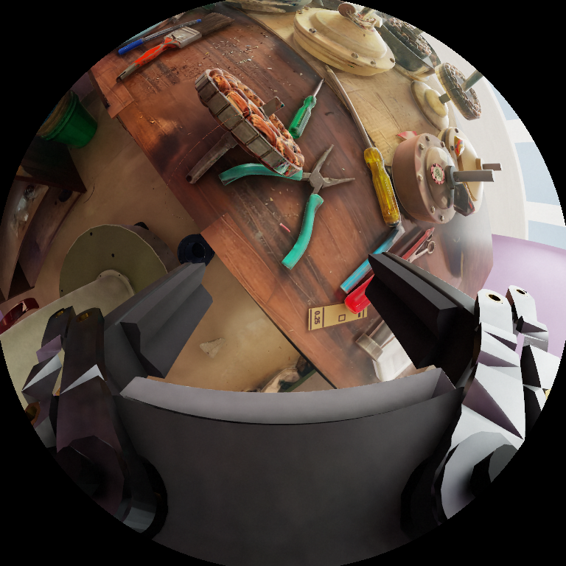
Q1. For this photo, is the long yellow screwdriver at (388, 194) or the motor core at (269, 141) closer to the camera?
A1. the motor core

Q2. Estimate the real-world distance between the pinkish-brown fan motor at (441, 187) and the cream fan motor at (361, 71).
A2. 22.0 centimetres

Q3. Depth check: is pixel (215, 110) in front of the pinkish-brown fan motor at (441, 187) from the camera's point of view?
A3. yes

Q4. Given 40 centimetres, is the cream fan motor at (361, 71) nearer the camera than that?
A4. yes

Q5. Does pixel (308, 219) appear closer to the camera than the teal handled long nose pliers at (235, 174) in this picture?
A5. no

